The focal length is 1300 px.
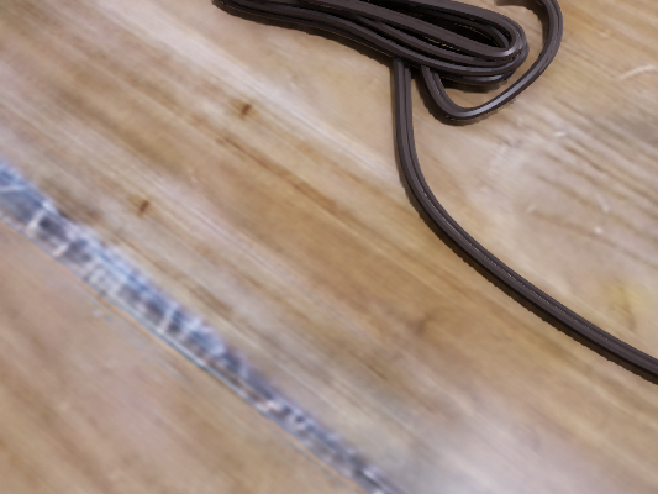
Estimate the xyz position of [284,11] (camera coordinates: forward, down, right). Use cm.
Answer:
(45.5, -8.2, -1.6)

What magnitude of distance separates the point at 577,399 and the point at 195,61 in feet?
0.58

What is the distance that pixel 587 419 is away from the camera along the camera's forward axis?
0.38 metres

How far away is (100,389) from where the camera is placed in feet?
1.28

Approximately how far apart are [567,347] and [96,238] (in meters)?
0.15

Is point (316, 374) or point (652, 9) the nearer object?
point (316, 374)

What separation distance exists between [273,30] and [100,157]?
7.8 centimetres

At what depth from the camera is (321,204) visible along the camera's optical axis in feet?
1.39

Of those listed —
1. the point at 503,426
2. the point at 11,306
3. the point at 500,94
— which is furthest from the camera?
the point at 500,94

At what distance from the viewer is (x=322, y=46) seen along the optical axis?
0.46 m

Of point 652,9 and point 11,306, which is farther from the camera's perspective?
point 652,9

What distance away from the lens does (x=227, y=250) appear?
0.41 metres

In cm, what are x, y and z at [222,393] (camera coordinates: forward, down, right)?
(38.9, 4.4, -3.2)

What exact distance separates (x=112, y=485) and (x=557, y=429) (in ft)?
0.42

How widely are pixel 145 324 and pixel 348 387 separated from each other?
6.7cm

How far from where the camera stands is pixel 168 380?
0.39 metres

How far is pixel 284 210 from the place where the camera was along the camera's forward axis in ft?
1.38

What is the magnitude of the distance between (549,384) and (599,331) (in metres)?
0.02

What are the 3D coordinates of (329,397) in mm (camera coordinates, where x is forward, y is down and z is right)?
(387, 45, 0)

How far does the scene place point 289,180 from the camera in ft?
1.40

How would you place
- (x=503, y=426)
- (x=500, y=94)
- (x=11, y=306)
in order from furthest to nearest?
(x=500, y=94), (x=11, y=306), (x=503, y=426)

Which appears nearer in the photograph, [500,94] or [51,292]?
[51,292]

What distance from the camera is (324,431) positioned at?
0.38 meters
